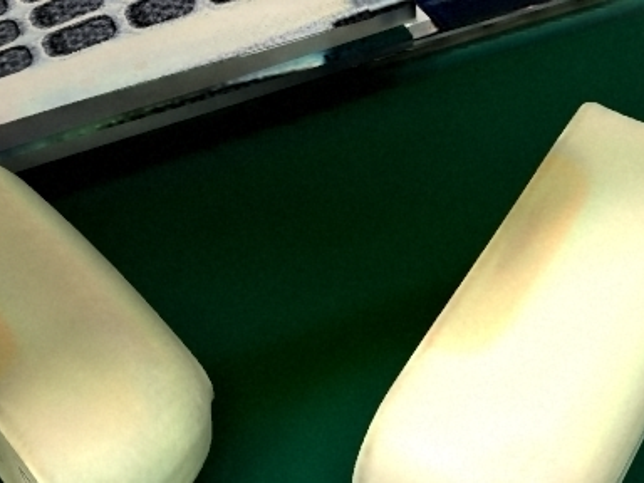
Query: Depth check: is the surface at (299,272) in front of the surface at (564,186) from the camera's point of view? (Y/N)
Result: N
Query: If I'm looking through this camera, how far away is the surface at (472,317), in centimetres? Digits only.
Result: 18.4
Query: Check the photo: how much farther is the surface at (240,158) than the surface at (361,379), in centimetres? Digits only.
Result: 5.5
Query: How far away does the surface at (542,39) sit from the point where this was shot, in centimetres? Digits only.
Result: 30.3
Query: What is the depth value of the surface at (19,364), in centimetres? Digits only.
Result: 18.7
